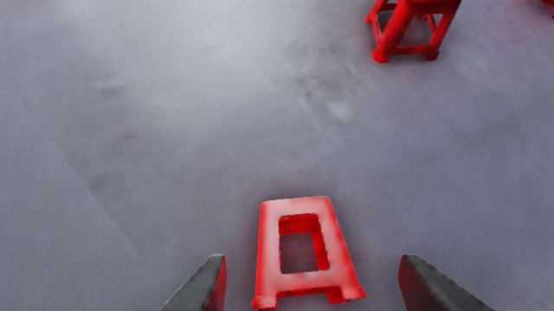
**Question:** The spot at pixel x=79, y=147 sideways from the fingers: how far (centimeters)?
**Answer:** I'd say 11.6 centimeters to the left.

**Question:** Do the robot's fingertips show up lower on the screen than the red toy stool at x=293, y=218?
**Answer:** Yes.

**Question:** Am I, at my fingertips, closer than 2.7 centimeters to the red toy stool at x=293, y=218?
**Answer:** No

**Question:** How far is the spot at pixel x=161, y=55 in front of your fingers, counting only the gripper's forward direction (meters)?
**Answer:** About 0.118 meters along the axis.

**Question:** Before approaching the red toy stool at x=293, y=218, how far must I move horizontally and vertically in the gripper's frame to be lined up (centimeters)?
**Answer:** The gripper should go 0.4 centimeters to the left and 1.4 centimeters down.

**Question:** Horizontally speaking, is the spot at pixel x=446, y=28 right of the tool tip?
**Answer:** Yes

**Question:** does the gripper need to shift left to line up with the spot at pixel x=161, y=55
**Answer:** Yes

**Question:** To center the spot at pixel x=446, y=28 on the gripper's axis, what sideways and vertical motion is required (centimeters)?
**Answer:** To line the gripper up with the spot at pixel x=446, y=28 in its own frame, it should move 7.8 centimeters to the right and 6.9 centimeters up.

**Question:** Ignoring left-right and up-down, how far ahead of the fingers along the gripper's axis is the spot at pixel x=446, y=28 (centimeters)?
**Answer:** Close to 10.0 centimeters.

